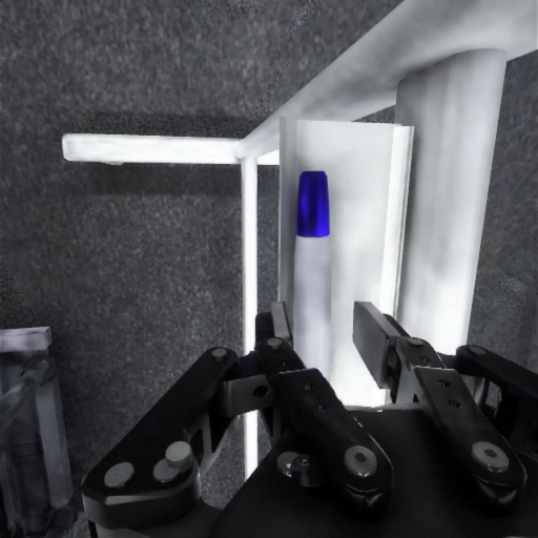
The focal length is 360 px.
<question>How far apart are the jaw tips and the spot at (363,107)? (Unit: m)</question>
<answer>0.170 m</answer>
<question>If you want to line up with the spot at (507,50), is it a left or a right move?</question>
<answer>Right</answer>
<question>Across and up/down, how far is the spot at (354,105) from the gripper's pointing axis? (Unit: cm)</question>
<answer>Right: 4.2 cm and up: 10.4 cm</answer>
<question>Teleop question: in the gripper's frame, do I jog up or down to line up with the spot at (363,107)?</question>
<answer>Up</answer>
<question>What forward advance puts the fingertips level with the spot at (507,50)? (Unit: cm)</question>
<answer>0.9 cm</answer>
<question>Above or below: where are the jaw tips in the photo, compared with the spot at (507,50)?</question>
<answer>Below</answer>
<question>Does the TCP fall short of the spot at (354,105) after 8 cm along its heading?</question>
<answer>Yes</answer>
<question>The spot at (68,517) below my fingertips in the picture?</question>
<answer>Yes</answer>
